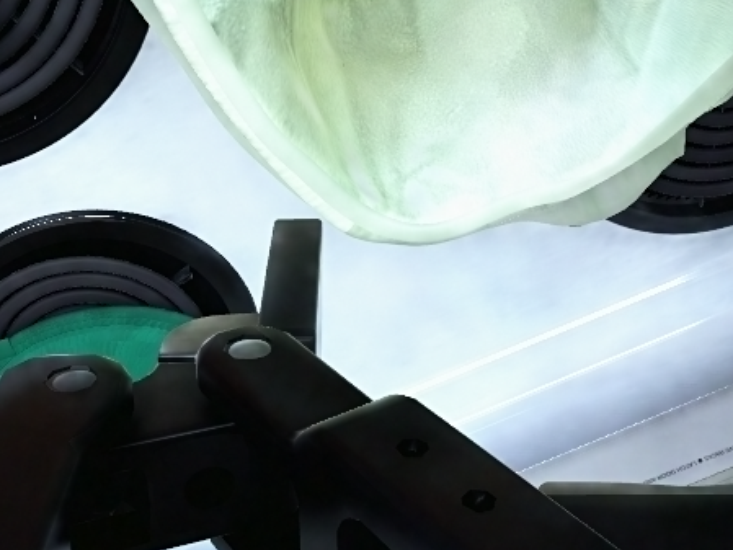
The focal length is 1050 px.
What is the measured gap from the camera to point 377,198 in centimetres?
39.4

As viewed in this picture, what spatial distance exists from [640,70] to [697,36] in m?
0.022

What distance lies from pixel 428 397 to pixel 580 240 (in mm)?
145

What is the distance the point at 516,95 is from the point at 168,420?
1.028 ft

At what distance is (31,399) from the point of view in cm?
10.6

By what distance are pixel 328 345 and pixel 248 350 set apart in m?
0.554

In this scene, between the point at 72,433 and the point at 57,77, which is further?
the point at 57,77

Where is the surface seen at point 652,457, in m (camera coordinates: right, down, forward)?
(0.159, 0.101, 0.576)

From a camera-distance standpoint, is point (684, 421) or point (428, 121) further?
point (684, 421)

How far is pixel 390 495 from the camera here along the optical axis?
8.6 cm

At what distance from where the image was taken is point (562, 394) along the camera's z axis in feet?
2.303

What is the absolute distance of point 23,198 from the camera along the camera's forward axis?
1.885 feet

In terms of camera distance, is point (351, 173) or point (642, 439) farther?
point (642, 439)

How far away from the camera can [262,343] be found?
0.116 metres

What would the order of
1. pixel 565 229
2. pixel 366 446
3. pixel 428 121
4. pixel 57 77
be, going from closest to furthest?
pixel 366 446, pixel 428 121, pixel 57 77, pixel 565 229

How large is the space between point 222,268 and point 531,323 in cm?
21.0

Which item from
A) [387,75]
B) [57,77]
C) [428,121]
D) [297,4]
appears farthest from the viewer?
[57,77]

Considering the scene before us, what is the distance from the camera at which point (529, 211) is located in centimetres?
38.2

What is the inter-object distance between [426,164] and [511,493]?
334 millimetres

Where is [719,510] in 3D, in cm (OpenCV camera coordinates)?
(3.2, 2.2, 9.5)

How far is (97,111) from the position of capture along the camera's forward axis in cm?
55.6

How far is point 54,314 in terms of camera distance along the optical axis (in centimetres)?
60.2

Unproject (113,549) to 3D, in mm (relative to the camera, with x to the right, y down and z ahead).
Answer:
(-27, 30, 114)
